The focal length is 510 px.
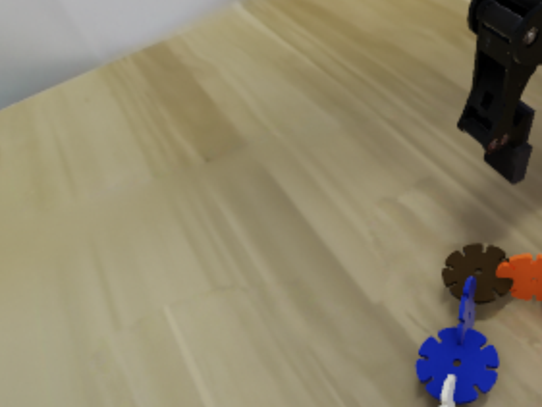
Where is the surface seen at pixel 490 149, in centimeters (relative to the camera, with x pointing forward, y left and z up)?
(18.0, -8.2, 2.0)

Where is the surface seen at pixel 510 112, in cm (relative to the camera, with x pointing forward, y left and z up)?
(17.1, -8.5, 3.2)

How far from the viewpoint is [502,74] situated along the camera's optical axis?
16.8 centimetres

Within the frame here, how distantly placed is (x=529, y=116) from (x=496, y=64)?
1.10 inches

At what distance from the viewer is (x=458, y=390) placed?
176mm

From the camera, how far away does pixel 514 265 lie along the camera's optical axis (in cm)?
19.5

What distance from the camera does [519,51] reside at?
0.149m

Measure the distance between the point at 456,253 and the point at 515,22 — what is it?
4.23 inches

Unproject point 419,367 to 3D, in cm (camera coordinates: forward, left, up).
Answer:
(18.9, -5.8, -6.5)

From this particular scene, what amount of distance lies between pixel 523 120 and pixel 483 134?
0.73 inches

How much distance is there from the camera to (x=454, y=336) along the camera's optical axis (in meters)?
0.192

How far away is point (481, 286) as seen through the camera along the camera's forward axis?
0.671 feet

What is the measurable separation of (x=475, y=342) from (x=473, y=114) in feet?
0.294

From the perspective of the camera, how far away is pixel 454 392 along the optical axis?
176 mm

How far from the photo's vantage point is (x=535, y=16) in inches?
5.64

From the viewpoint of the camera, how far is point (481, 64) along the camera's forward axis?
17.3 cm

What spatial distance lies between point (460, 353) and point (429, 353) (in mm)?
12
